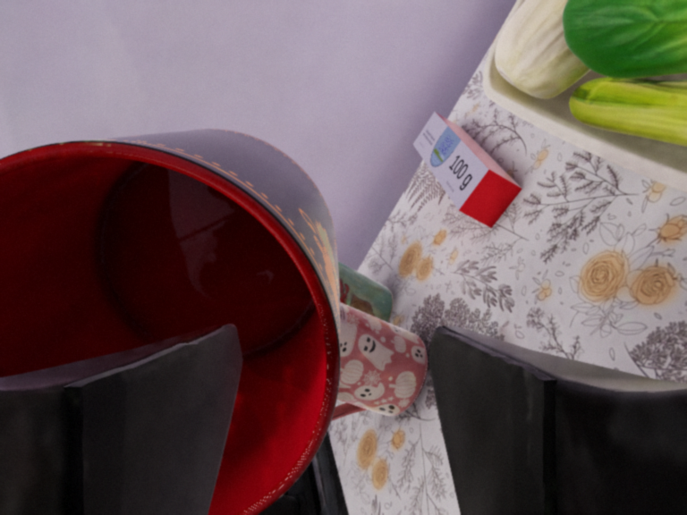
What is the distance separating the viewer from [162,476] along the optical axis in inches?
3.05

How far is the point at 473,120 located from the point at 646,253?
1.081ft

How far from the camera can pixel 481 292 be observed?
19.51 inches

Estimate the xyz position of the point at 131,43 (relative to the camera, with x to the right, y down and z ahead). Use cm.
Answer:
(-25.9, -26.1, 65.3)

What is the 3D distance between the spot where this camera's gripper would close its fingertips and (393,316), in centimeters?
51.3

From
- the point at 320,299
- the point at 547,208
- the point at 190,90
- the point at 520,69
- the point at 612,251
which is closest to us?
the point at 320,299

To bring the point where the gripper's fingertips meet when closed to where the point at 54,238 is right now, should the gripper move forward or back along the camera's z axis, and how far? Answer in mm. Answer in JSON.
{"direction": "forward", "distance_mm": 67}

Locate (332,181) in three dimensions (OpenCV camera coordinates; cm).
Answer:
(-1.6, -10.9, 77.4)

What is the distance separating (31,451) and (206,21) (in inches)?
27.47

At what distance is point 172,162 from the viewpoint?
11.2 centimetres

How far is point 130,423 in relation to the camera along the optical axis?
0.07 m

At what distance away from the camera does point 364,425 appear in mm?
584

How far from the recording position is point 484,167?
498mm

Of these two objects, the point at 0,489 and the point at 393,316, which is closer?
the point at 0,489

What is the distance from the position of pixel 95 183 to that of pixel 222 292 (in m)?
0.07

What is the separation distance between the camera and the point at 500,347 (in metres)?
0.09

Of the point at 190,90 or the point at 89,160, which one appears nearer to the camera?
the point at 89,160

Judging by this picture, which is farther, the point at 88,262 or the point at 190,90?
the point at 190,90

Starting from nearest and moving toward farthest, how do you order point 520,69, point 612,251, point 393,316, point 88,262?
point 88,262
point 612,251
point 520,69
point 393,316

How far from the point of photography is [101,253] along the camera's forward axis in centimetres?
22.3

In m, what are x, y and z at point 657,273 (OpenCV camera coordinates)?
(0.202, 0.010, 0.345)

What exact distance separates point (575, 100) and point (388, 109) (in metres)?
0.35

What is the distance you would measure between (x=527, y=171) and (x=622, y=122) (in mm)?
129

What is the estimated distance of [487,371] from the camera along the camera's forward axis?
0.08m

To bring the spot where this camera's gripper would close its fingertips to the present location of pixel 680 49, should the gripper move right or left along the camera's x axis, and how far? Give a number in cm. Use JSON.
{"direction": "right", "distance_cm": 20.0}

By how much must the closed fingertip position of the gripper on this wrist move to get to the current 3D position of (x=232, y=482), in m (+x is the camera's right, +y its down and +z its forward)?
(-0.030, 0.051, 0.034)

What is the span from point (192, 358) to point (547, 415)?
0.184 ft
